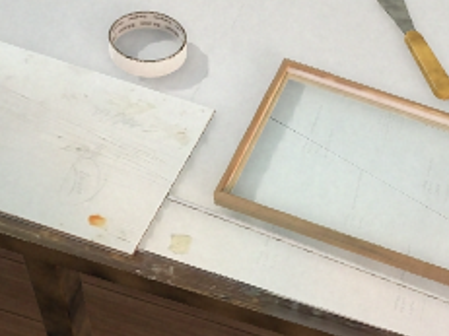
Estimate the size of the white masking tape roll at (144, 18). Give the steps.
Real span ≈ 8.6 cm
Edges: (108, 44), (186, 44)
Span in the image = 186 - 108 = 78 px
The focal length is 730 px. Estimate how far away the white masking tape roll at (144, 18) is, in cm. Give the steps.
Distance from the camera = focal length × real span / span in the image = 730 × 8.6 / 78 = 80.5 cm
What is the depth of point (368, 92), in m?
0.819
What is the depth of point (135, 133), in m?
0.746
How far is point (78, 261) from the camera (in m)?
0.666
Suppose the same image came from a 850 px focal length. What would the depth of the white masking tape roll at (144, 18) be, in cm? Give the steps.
Distance from the camera = focal length × real span / span in the image = 850 × 8.6 / 78 = 93.7 cm
